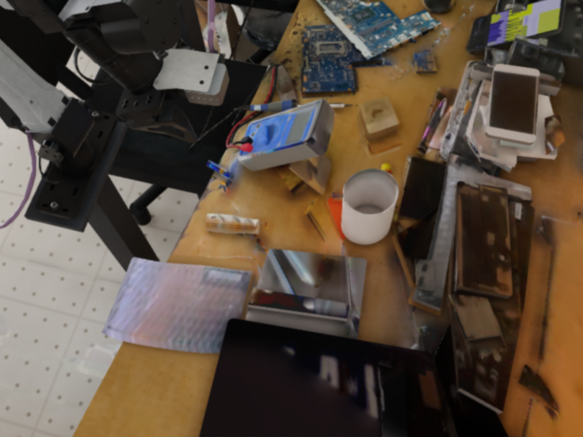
Could you estimate how far the spot at pixel (58, 435) is from the camera (metres)? I'd estimate 1.672 m.
Could you estimate how far the bubble wrap bag at pixel (206, 292) is from the camera (metres)? I'd estimate 1.007 m.
Could you estimate how far the spot at pixel (298, 137) is from the camera (metres)? I'd estimate 0.994 m.
